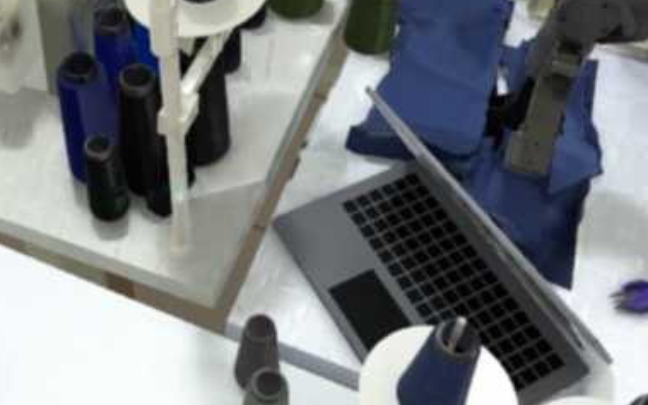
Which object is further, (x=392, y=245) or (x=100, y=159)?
(x=392, y=245)

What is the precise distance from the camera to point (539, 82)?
89.6cm

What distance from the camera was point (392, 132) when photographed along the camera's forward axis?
1.04m

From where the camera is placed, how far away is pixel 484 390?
711 mm

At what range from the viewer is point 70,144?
911 mm

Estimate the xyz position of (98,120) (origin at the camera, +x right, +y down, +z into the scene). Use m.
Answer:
(-0.237, -0.086, 0.880)

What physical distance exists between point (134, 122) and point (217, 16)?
0.18m

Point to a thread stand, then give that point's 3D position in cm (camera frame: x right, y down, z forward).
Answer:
(219, 21), at (-9.0, -15.6, 72.8)

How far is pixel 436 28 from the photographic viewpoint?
1175 mm

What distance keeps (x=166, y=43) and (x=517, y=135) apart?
1.301ft

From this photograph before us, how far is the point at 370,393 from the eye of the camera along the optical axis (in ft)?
2.28

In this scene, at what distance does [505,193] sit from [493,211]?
3.1cm

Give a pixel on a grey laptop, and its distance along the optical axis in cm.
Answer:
(430, 233), 100.5 cm

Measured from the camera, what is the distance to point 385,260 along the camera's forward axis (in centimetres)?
97.4

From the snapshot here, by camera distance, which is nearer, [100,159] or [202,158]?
[100,159]

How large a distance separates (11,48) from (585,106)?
0.73 metres

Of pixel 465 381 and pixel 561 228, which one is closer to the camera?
pixel 465 381

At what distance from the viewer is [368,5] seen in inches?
43.49

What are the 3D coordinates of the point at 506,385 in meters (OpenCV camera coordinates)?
(0.146, 0.147, 0.710)

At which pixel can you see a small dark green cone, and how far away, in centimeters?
(105,197), 90.0 centimeters

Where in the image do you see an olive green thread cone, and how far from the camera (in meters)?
(380, 16), 1.115 meters
